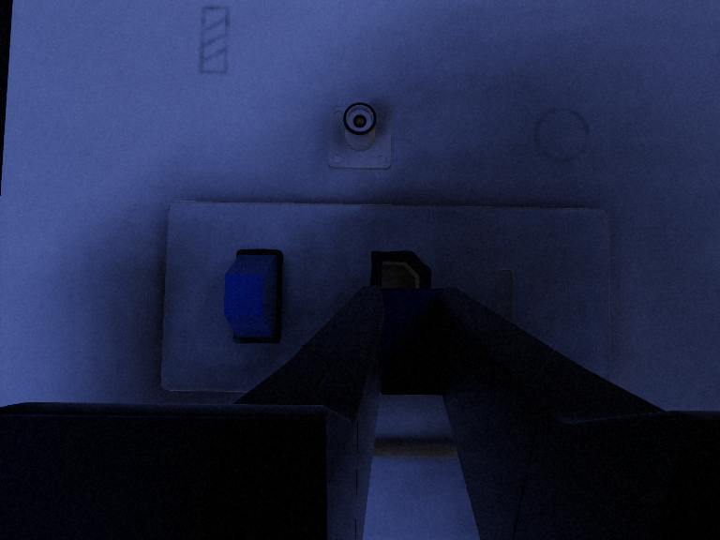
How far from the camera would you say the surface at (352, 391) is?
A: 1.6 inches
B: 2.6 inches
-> B
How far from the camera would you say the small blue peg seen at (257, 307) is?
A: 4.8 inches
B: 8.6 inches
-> A
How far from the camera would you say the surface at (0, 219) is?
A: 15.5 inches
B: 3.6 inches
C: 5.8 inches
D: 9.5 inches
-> C
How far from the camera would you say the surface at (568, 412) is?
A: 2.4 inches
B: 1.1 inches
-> A
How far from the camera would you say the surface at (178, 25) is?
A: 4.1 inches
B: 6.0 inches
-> B
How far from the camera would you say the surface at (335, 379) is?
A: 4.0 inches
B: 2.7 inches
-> B
